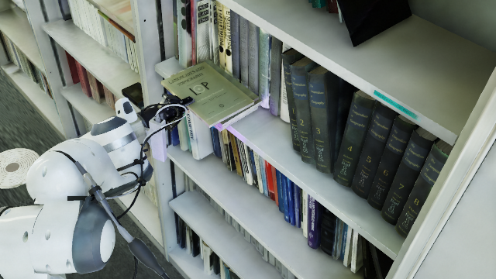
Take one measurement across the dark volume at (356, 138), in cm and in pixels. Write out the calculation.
Physical size ≈ 5.3 cm
Edges: (343, 134), (364, 141)
Apparent size = sqrt((364 - 343)^2 + (141 - 134)^2) = 22 px
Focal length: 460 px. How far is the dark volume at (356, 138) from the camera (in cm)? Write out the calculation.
Depth = focal length * physical size / apparent size = 460 * 5.3 / 22 = 110.8 cm
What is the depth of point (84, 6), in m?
2.098
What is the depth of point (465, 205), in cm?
69.1
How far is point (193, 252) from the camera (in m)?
2.252
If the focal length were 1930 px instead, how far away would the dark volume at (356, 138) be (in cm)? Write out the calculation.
Depth = focal length * physical size / apparent size = 1930 * 5.3 / 22 = 465.0 cm
